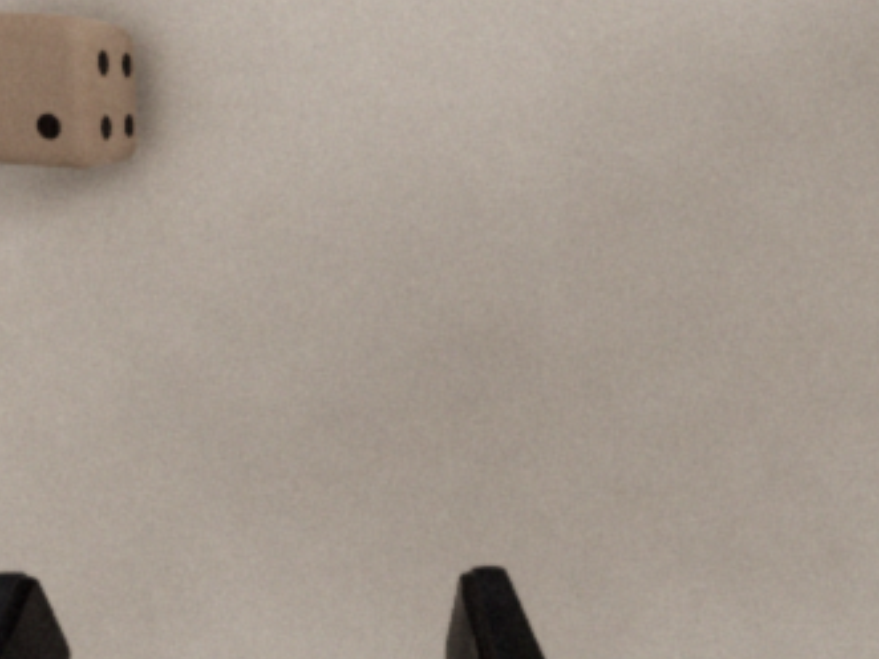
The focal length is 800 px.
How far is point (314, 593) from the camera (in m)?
0.23
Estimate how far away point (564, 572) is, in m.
0.22
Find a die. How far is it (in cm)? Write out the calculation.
Position in the image: (88, 91)
Endpoints: (43, 13), (43, 166)
Span in the image = 166 − 13 = 153 px
Actual span ≈ 2.9 cm
Distance = focal length × actual span ÷ span in the image = 800 × 2.9 ÷ 153 = 15.2 cm
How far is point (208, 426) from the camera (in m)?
0.22
